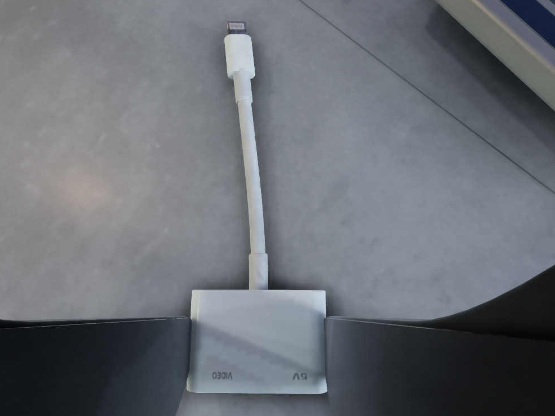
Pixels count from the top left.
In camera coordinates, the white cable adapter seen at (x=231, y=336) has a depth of 9.4 cm.
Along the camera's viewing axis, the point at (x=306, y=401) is 10.0 cm out.
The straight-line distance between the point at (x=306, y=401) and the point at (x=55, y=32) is 15.5 cm.
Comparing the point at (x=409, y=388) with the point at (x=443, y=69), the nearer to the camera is the point at (x=409, y=388).
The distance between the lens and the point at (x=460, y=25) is 12.5 cm.
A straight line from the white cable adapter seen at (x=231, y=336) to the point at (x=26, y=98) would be 11.2 cm long.
